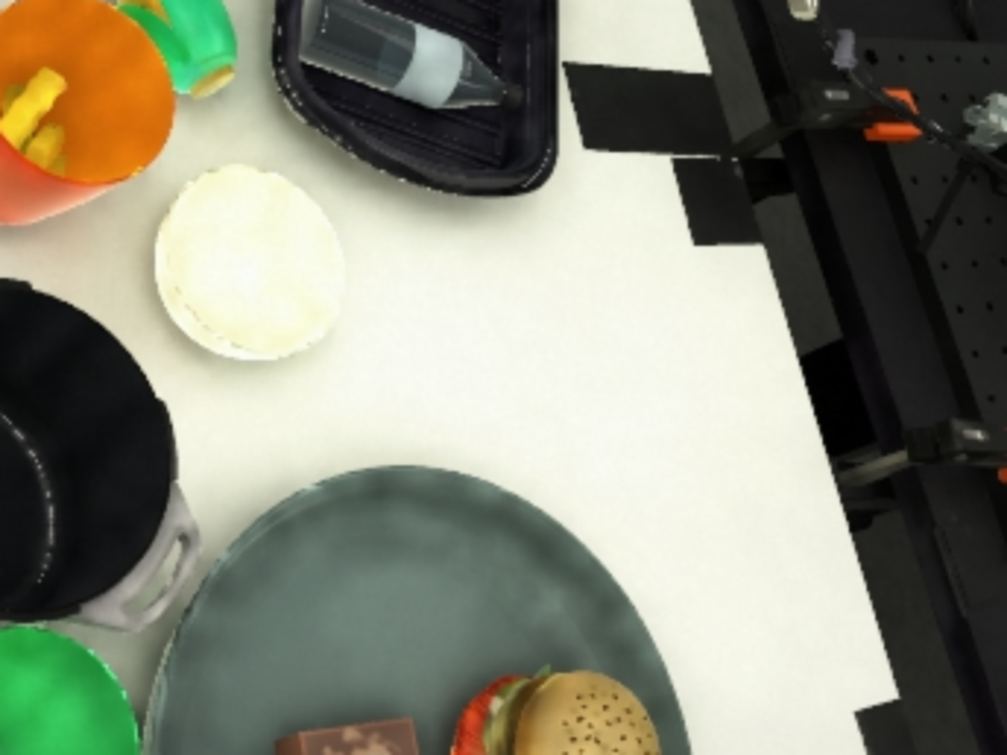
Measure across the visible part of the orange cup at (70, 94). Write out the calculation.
Actual size ≈ 8.9 cm
Endpoints: (28, 222), (102, 0)
Size in pixels = √((102 - 28)² + (222 - 0)²) = 234 px
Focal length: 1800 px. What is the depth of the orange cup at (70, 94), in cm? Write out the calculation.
Depth = focal length · actual size / size in pixels = 1800 · 8.9 / 234 = 68.5 cm
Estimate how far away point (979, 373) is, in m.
0.960
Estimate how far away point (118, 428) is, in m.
0.647
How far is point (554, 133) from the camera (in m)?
0.855
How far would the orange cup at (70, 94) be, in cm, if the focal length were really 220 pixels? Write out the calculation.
Depth = focal length · actual size / size in pixels = 220 · 8.9 / 234 = 8.4 cm
